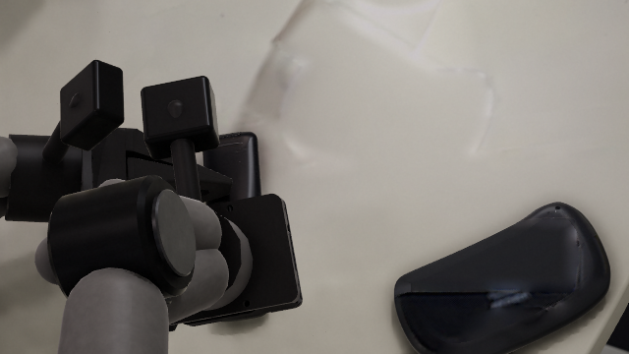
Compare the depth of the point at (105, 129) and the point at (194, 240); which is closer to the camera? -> Going with the point at (194, 240).
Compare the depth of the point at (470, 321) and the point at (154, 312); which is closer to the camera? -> Going with the point at (154, 312).
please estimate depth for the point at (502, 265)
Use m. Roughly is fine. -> Close to 1.4 m.
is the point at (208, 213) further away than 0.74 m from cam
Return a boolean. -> True
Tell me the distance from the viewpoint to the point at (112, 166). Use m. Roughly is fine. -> 1.5 m from the camera.
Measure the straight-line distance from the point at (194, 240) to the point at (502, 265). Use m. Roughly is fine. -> I get 0.3 m.
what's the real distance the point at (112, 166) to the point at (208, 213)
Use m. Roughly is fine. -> Approximately 0.2 m.
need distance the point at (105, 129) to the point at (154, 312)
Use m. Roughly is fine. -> Estimated: 0.3 m.
